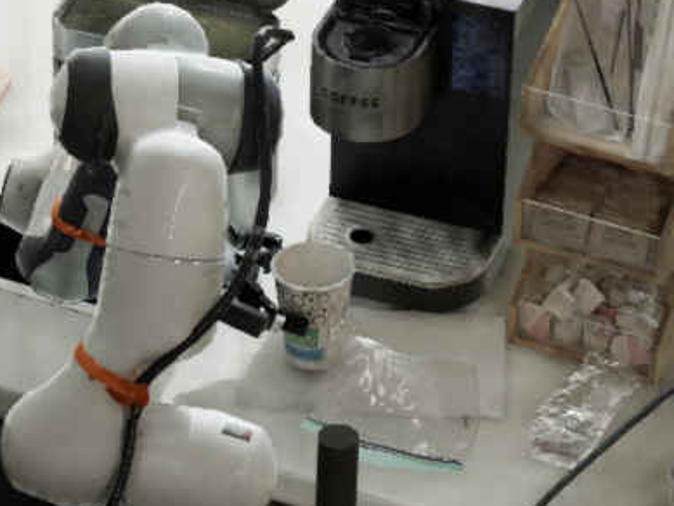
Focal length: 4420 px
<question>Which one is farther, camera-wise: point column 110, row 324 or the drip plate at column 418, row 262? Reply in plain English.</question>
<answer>That would be the drip plate at column 418, row 262.</answer>
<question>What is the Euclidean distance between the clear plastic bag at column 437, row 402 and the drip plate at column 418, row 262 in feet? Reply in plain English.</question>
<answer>Close to 0.9 feet.</answer>
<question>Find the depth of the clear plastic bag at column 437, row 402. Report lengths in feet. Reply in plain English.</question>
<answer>Maybe 14.8 feet.</answer>
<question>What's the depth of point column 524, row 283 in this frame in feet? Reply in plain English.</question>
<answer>Roughly 15.3 feet from the viewpoint.</answer>
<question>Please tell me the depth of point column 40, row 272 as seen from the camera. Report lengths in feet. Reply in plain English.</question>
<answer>It's about 14.5 feet away.</answer>
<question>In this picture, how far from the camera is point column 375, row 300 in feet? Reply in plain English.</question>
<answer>Looks like 15.5 feet.</answer>
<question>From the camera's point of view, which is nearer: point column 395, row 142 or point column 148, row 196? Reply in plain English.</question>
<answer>Going with point column 148, row 196.</answer>
